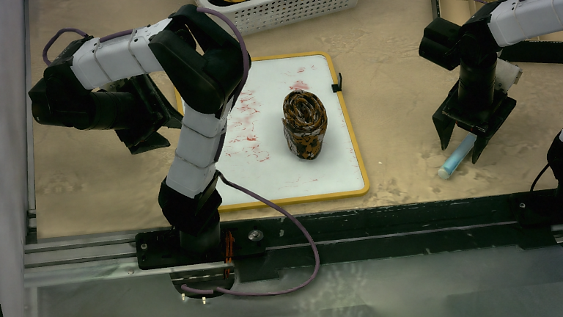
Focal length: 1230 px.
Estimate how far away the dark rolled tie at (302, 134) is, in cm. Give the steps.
True span ≈ 11.4 cm
Edge pixels: (300, 158), (307, 91)
Apparent span = sqrt((307 - 300)^2 + (158 - 91)^2) = 67 px
Depth = focal length * true span / apparent span = 1230 * 11.4 / 67 = 209.3 cm
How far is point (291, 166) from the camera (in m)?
2.062
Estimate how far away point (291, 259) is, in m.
1.921
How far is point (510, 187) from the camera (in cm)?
205.1
